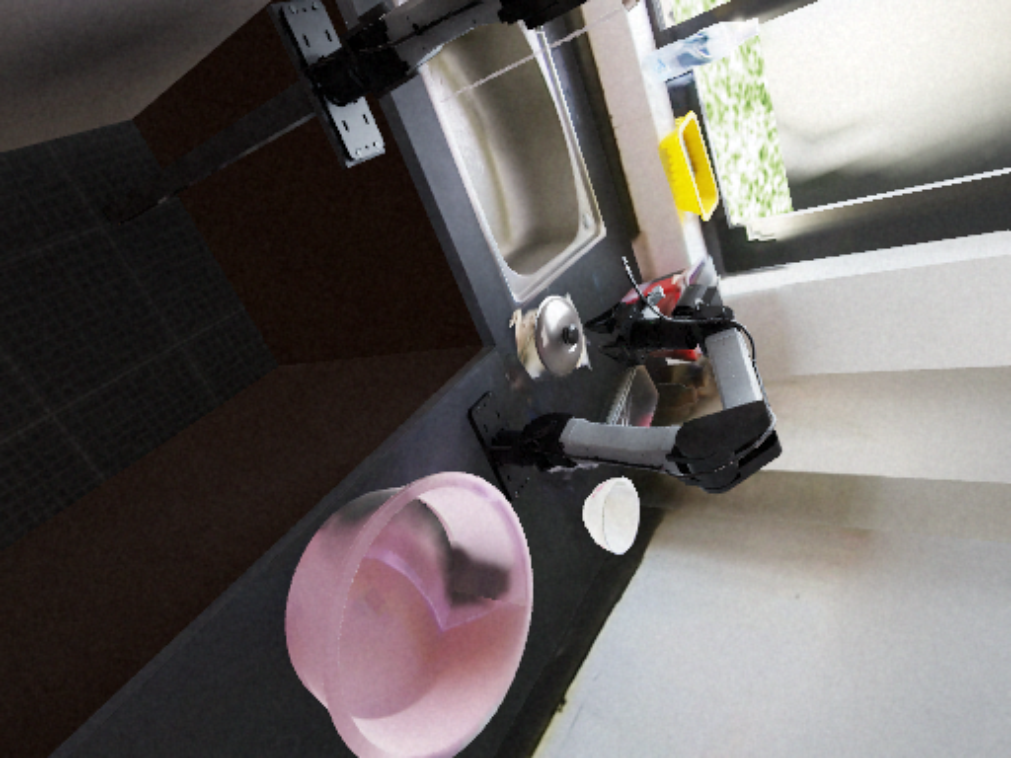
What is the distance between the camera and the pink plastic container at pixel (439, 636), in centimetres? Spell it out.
ninety-four centimetres

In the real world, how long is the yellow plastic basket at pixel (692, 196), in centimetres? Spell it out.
twenty centimetres

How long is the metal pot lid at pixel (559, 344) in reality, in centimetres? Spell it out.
sixteen centimetres

